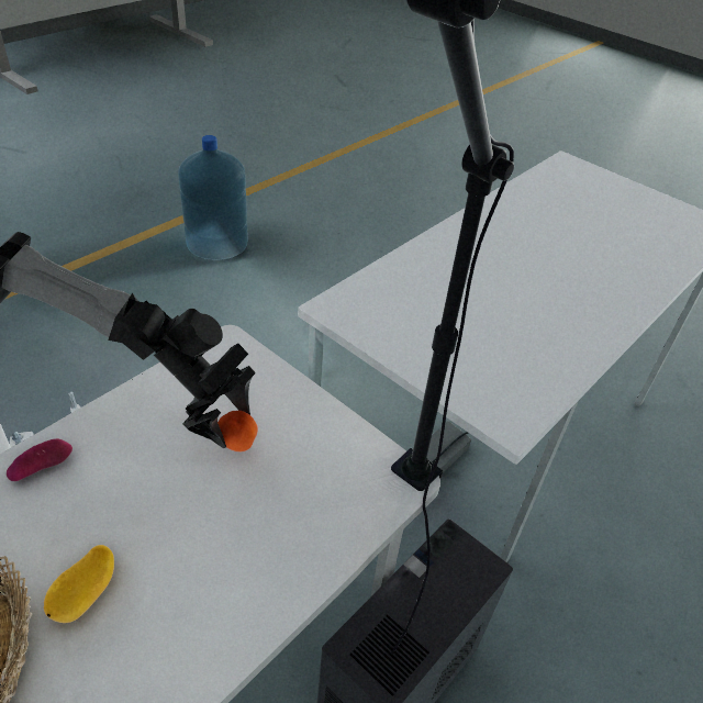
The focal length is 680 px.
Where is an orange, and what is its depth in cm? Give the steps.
Pixel: (236, 439)
Opposite edges: (232, 410), (246, 450)
Size in the image = √((246 - 232)² + (450 - 410)²) = 42 px
True size ≈ 7.6 cm
Distance from the camera = focal length · true size / size in the image = 680 · 7.6 / 42 = 123.0 cm
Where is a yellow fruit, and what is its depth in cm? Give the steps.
Pixel: (63, 606)
Opposite edges: (66, 570), (95, 599)
Size in the image = √((95 - 66)² + (599 - 570)²) = 41 px
True size ≈ 6.2 cm
Distance from the camera = focal length · true size / size in the image = 680 · 6.2 / 41 = 102.8 cm
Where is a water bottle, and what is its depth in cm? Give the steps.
Pixel: (212, 174)
Opposite edges: (207, 135), (221, 259)
Size in the image = √((221 - 207)² + (259 - 135)²) = 125 px
True size ≈ 51.2 cm
Distance from the camera = focal length · true size / size in the image = 680 · 51.2 / 125 = 278.5 cm
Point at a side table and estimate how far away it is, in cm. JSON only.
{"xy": [582, 256], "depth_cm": 179.3}
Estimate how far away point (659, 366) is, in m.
2.315
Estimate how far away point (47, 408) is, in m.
2.261
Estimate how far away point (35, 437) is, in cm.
123.8
